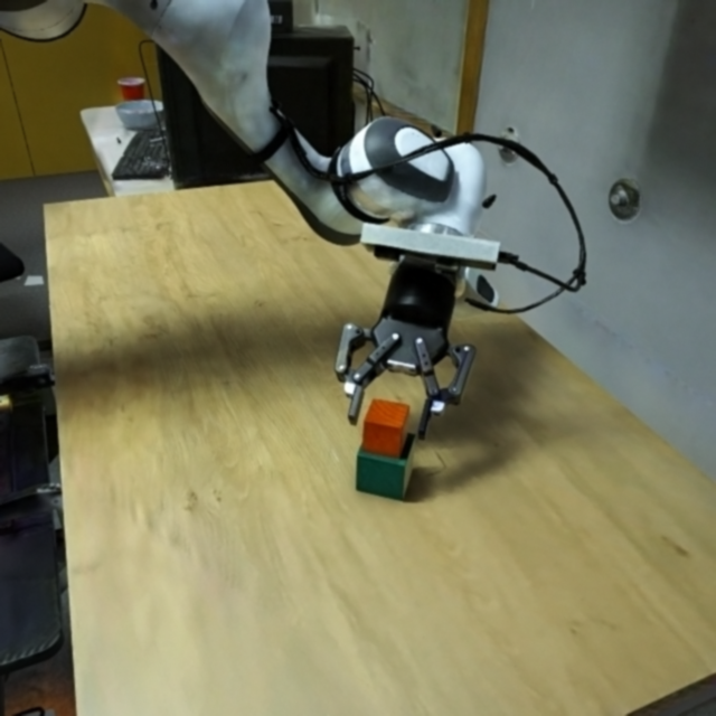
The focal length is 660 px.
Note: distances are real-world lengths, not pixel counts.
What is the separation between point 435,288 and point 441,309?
23 millimetres

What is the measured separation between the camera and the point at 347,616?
56.7 centimetres

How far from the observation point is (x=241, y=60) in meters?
0.64

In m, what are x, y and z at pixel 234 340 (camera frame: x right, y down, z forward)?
(-0.172, -0.024, 0.923)

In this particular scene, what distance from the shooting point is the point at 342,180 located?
711mm

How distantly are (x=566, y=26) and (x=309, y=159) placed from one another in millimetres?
779

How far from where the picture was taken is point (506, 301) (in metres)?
1.64

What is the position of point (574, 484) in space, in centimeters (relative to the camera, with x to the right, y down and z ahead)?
(23.0, 13.5, 70.7)

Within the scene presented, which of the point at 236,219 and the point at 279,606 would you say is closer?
the point at 279,606

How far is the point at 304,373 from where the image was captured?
0.86 m

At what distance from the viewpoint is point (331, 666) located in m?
0.53

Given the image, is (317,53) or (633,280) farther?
(317,53)

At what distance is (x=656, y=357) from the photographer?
4.069 feet

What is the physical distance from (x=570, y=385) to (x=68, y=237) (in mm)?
894

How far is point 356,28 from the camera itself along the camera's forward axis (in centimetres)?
203.3

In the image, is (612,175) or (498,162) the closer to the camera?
(612,175)

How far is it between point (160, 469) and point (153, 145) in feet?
5.57
